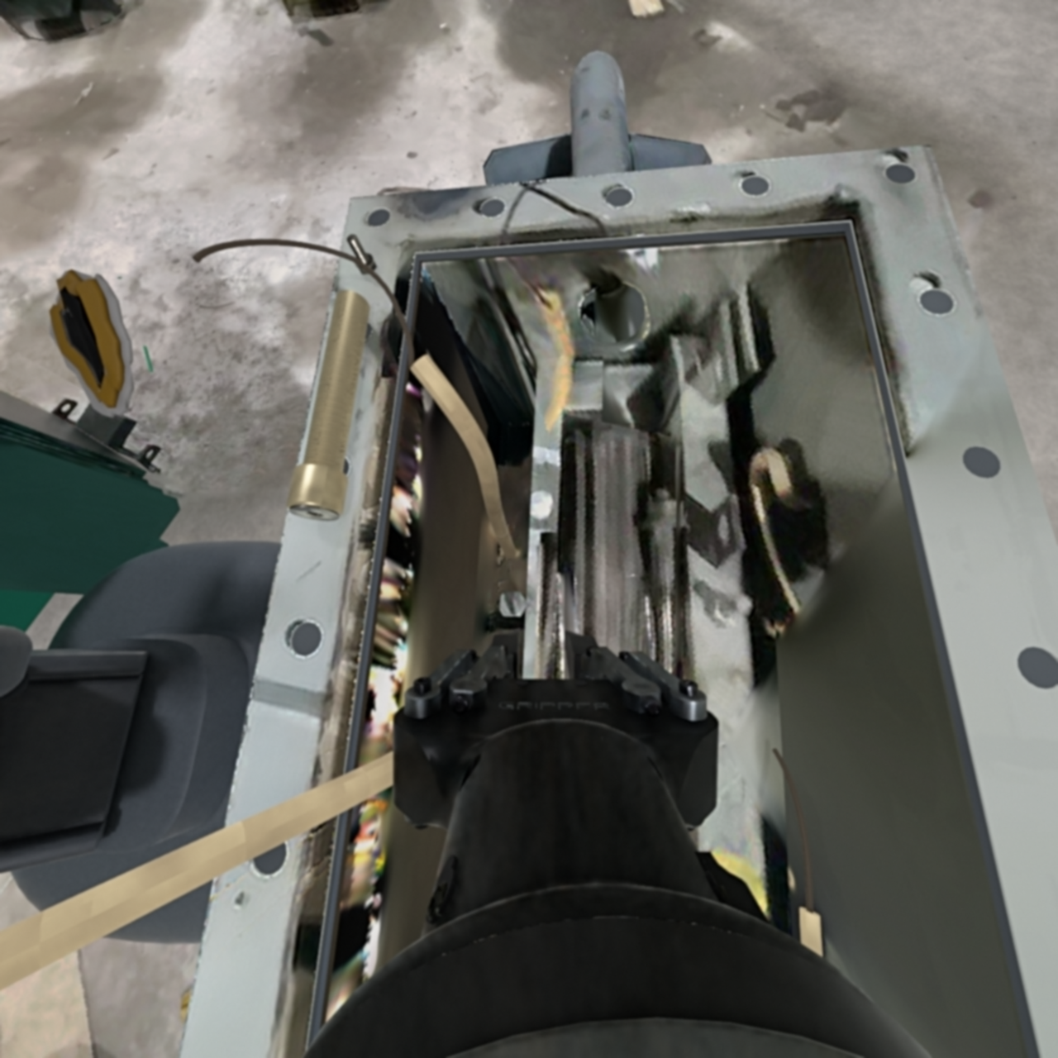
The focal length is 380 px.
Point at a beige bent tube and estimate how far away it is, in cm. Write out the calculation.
Position in the image: (229, 847)
Edge pixels: (183, 846), (203, 884)
Size in pixels = √((203 - 183)² + (884 - 846)²) = 43 px
Physical size ≈ 1.1 cm
Depth = focal length × physical size / size in pixels = 380 × 1.1 / 43 = 9.7 cm
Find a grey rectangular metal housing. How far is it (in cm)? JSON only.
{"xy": [993, 560], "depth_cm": 15.2}
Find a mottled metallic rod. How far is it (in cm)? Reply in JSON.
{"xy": [545, 650], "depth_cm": 23.3}
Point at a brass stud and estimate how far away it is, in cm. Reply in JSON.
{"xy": [328, 444], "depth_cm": 17.4}
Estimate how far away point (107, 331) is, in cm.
31.7
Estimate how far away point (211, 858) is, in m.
0.102
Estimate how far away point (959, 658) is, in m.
0.145
